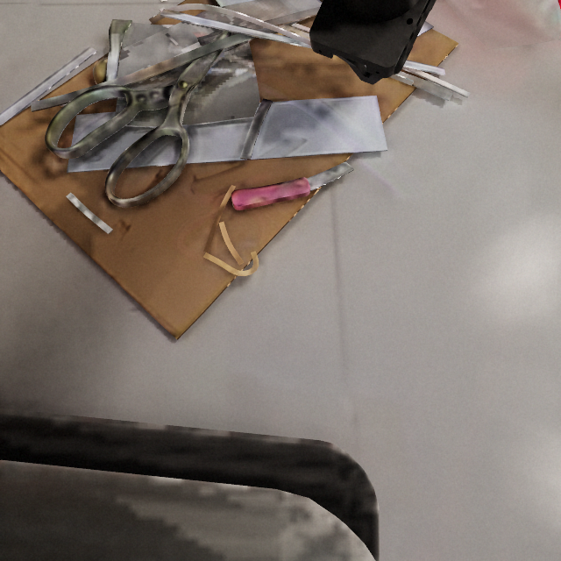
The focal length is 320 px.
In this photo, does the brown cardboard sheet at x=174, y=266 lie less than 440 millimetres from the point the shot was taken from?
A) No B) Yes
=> B) Yes
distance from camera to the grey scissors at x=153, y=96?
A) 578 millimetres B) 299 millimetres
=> B) 299 millimetres
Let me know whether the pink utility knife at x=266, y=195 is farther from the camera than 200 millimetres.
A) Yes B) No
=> A) Yes
